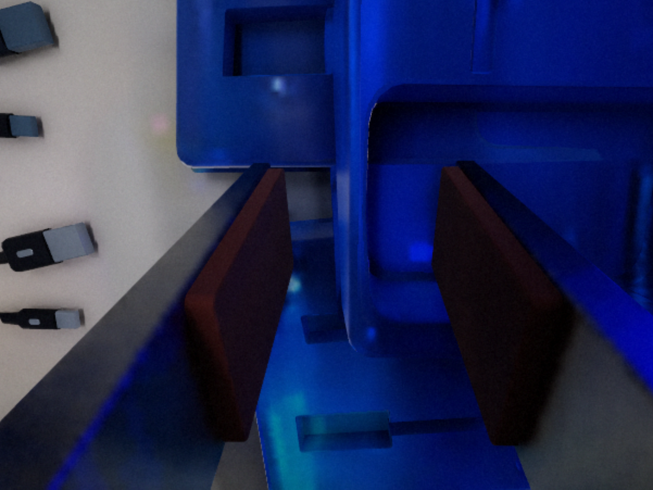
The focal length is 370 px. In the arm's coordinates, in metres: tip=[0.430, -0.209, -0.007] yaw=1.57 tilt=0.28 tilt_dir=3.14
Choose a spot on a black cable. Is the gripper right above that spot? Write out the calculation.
Black cable: pixel (29, 32)
Going straight down, the gripper lands at: (361, 211)
Error right in the image: about -0.101 m
Error up in the image: about 0.051 m
Image right, in the arm's axes = (cos(yaw), sin(yaw)) = (cos(1.57), sin(1.57)) = (0.001, 1.000)
Image up, in the arm's axes = (-sin(yaw), cos(yaw)) = (-1.000, 0.001)
Move = error right * image right + error up * image up = -0.101 * (0.001, 1.000) + 0.051 * (-1.000, 0.001) = (-0.051, -0.101) m
New position = tip + move = (0.430, -0.209) + (-0.051, -0.101) = (0.379, -0.310) m
Length of the move = sqrt((-0.051)^2 + (-0.101)^2) = 0.113 m
Lined up (within 0.02 m)? 0.113 >= 0.02, so no
